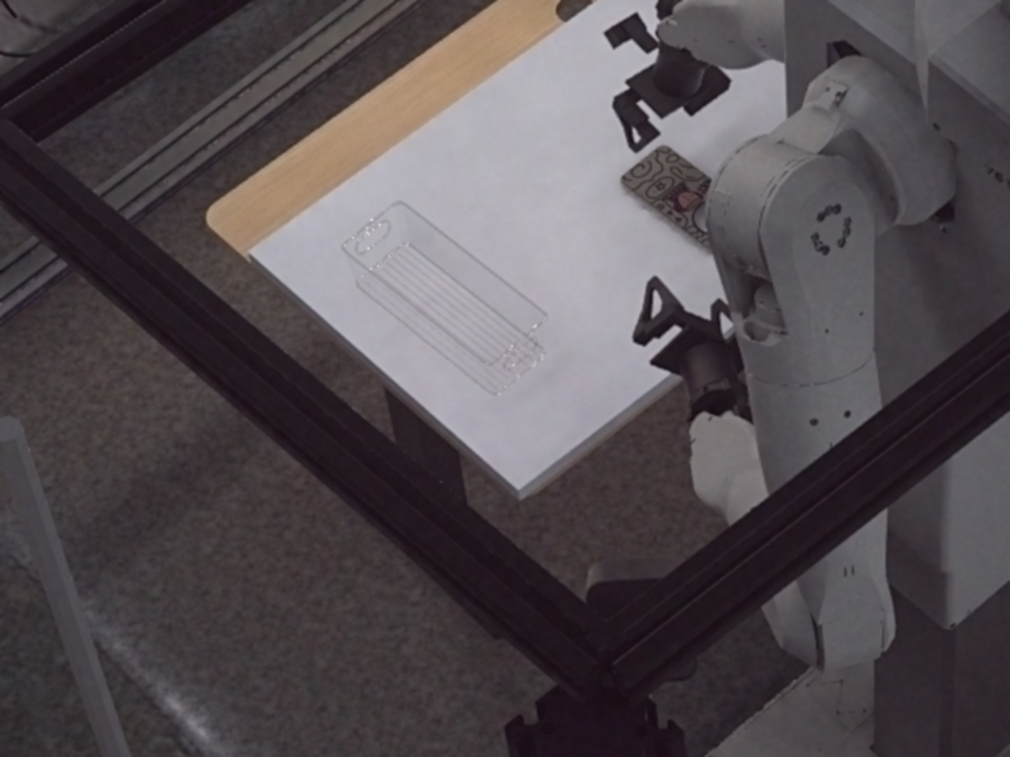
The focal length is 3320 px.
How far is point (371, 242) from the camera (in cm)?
399.1
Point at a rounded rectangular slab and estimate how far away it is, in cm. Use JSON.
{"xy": [665, 190], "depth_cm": 398.3}
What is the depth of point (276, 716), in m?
4.286
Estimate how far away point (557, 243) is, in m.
3.964
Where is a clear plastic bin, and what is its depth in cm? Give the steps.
Pixel: (478, 333)
Endpoints: (361, 227), (533, 365)
Size in the image = √((533 − 361)² + (365 − 227)²) = 221 px
Real size ≈ 27.2 cm
Depth = focal length × real size ÷ size in the image = 3320 × 27.2 ÷ 221 = 408.6 cm
